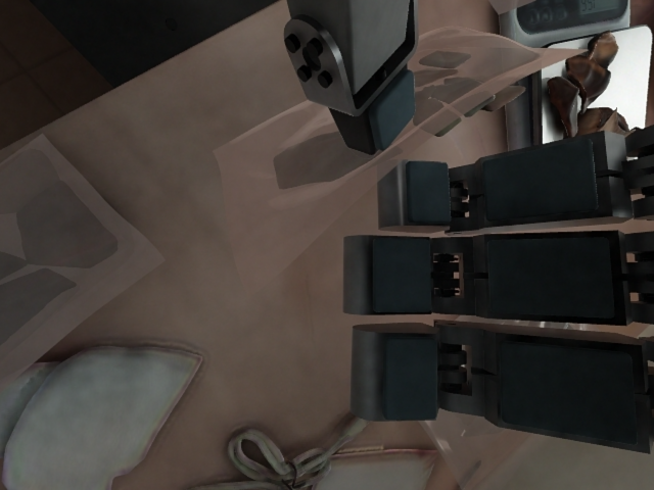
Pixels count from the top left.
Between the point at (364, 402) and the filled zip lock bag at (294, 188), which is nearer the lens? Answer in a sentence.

Of the filled zip lock bag at (294, 188) and the point at (364, 402), the lower depth value goes to the point at (364, 402).

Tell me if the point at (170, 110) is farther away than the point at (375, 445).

nope

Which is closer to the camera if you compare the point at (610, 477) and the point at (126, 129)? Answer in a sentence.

When the point at (610, 477) and the point at (126, 129) are compared by distance to the camera, the closer is the point at (126, 129).

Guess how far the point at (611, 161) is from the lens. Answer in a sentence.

The z-distance from the camera to the point at (611, 161) is 8 centimetres.

